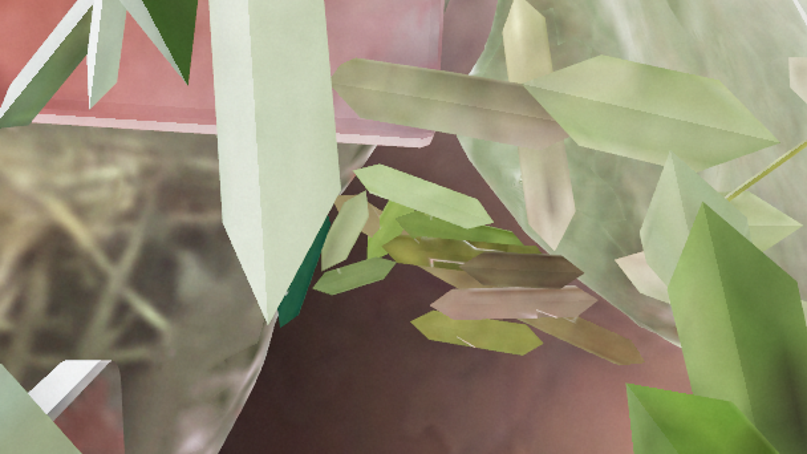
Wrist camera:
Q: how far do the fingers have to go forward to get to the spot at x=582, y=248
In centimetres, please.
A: 29 centimeters
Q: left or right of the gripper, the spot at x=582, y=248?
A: Right
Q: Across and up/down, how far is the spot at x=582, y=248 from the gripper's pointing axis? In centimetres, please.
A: Right: 7 centimeters; down: 4 centimeters
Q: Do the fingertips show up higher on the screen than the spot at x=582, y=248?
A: No
